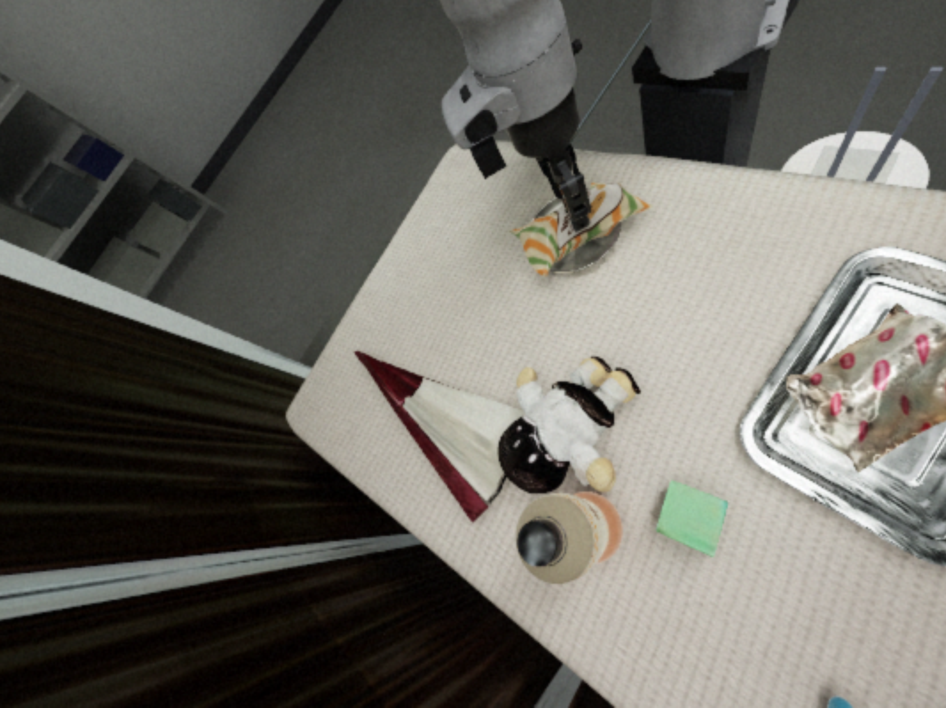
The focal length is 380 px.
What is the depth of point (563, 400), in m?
0.405
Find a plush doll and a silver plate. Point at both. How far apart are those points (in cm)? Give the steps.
Plush doll: pixel (558, 414), depth ≈ 40.6 cm
Silver plate: pixel (586, 258), depth ≈ 53.7 cm
Gap in the image plane ≈ 20.7 cm
Depth gap = 53.7 − 40.6 = 13.1 cm
Straight-line distance = √(gap in the image plane² + depth gap²) = √(20.7² + 13.1²) = 24.5 cm
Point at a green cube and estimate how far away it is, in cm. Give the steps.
Pixel: (685, 504)
Opposite edges: (683, 542), (702, 491)
Apparent size = √((702 − 683)² + (542 − 491)²) = 54 px
Physical size ≈ 4.8 cm
Distance from the camera = focal length × physical size ÷ apparent size = 380 × 4.8 ÷ 54 = 33.8 cm
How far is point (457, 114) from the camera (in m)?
0.356
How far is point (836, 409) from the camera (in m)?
0.336
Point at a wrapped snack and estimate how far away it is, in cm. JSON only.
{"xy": [913, 393], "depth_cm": 32.5}
